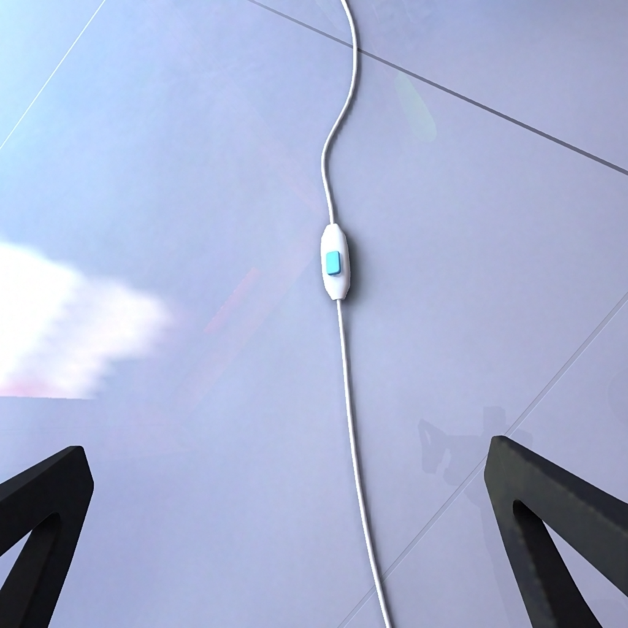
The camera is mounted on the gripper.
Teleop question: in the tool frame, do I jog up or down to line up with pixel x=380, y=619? Down
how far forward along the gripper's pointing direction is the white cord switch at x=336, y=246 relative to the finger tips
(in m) 0.298 m
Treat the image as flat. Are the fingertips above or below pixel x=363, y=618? Above
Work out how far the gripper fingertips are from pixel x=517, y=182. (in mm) 337 mm
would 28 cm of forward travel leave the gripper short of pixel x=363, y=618 No
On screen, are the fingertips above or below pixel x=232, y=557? Above
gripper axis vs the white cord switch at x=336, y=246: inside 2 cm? No
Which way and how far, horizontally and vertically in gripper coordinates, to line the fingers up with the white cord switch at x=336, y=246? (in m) 0.036 m right / 0.036 m down
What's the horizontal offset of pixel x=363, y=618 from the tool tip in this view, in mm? 48 mm right
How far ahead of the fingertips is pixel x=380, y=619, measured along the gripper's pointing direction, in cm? 11.3 cm
